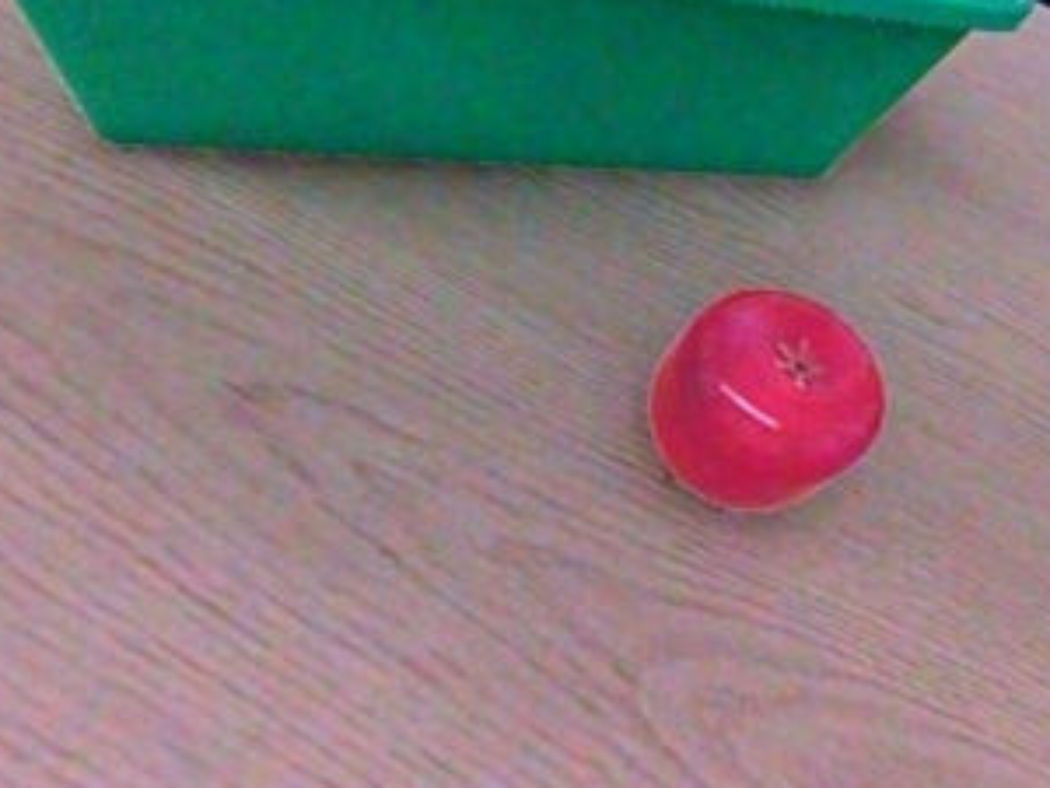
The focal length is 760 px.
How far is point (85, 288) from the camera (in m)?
0.269
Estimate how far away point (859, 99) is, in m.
0.359
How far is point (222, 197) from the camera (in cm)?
30.8
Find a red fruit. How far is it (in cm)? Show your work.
Pixel: (820, 401)
Edge pixels: (683, 482), (843, 322)
Size in pixels = √((843 - 683)² + (482 - 322)²) = 226 px
Real size ≈ 7.5 cm
Depth = focal length × real size / size in pixels = 760 × 7.5 / 226 = 25.2 cm
